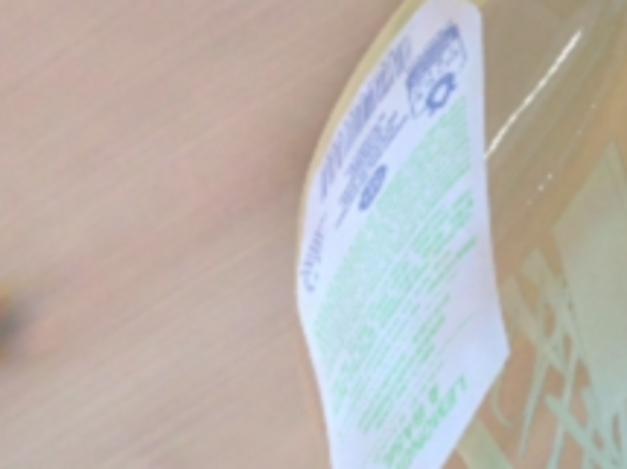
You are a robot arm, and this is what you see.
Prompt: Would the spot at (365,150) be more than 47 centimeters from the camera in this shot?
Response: No.

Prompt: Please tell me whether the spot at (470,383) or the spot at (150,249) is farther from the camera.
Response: Between the spot at (150,249) and the spot at (470,383), the one that lies farther from the camera is the spot at (150,249).

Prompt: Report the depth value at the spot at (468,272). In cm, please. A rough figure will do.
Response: The picture puts the spot at (468,272) at a depth of 24 centimeters.

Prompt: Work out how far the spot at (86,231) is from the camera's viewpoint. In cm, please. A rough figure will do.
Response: The distance from the camera to the spot at (86,231) is 33 centimeters.

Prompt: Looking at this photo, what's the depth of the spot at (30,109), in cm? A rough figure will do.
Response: The spot at (30,109) lies at roughly 32 centimeters from the camera.

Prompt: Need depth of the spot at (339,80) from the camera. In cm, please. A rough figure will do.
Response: The depth of the spot at (339,80) is 32 centimeters.

